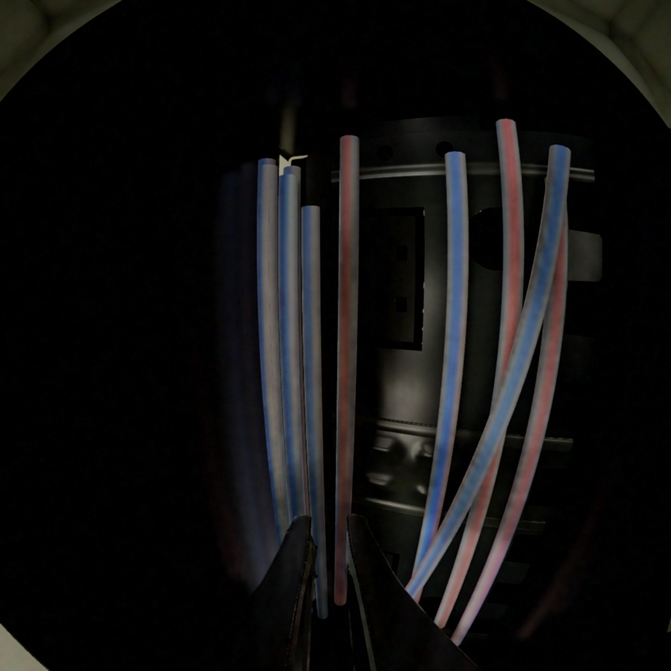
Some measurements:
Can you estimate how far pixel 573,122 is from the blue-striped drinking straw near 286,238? approx. 9.5 centimetres
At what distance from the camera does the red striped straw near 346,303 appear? approx. 9.6 centimetres
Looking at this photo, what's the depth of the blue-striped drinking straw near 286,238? approx. 9.4 centimetres
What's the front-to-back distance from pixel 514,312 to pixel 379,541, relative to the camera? approx. 3.6 centimetres
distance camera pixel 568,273 approx. 7.4 centimetres
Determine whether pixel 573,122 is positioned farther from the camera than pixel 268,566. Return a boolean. false
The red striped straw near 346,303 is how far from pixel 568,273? approx. 6.4 centimetres
